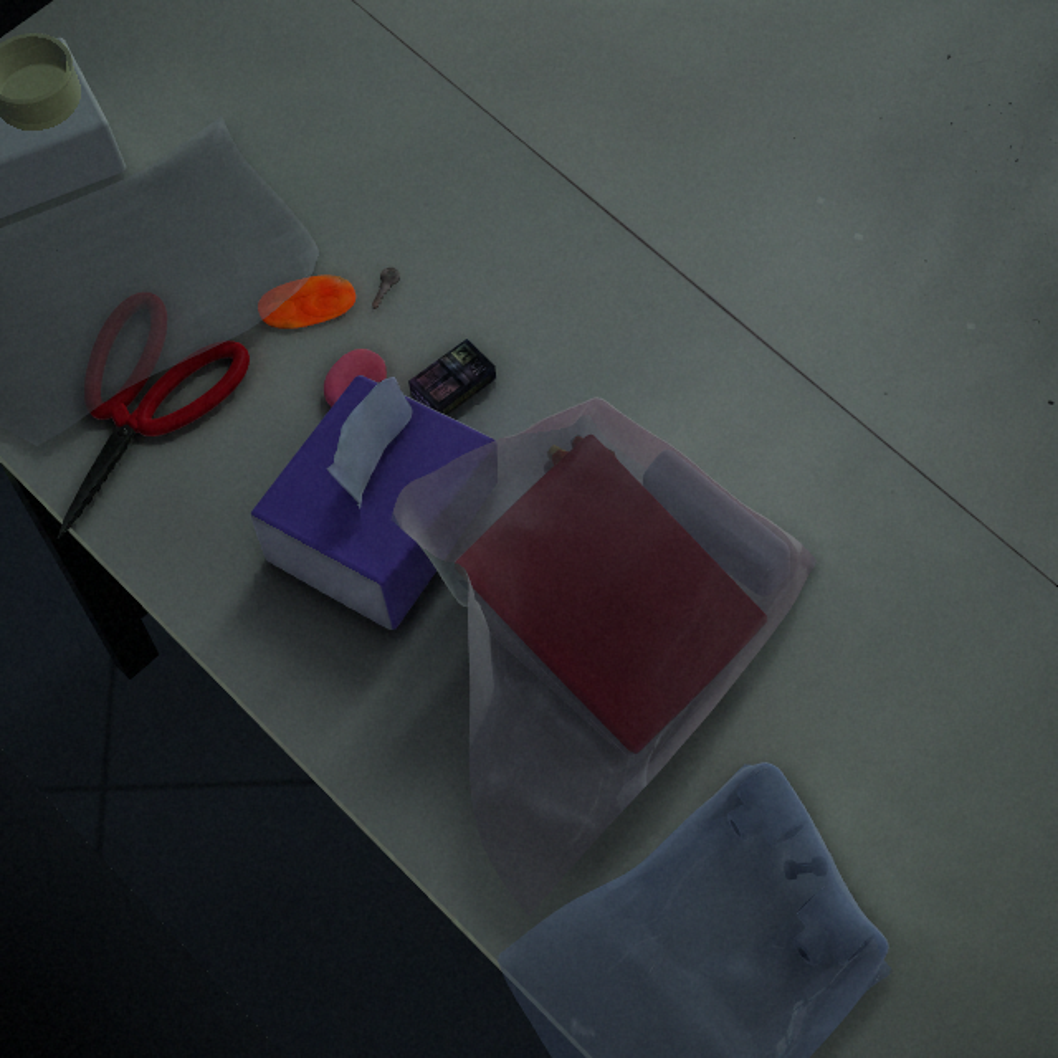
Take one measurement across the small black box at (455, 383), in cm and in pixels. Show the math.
True size ≈ 3.1 cm
Edge pixels: (438, 360), (468, 400)
Apparent size = √((468 - 438)² + (400 - 360)²) = 50 px
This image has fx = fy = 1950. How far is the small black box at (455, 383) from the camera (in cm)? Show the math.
Distance = focal length · true size / apparent size = 1950 · 3.1 / 50 = 120.9 cm
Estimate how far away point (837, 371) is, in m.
1.250
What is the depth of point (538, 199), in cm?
131.5
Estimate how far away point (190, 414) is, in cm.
123.8
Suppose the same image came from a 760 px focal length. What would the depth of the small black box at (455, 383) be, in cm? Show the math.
Distance = focal length · true size / apparent size = 760 · 3.1 / 50 = 47.1 cm
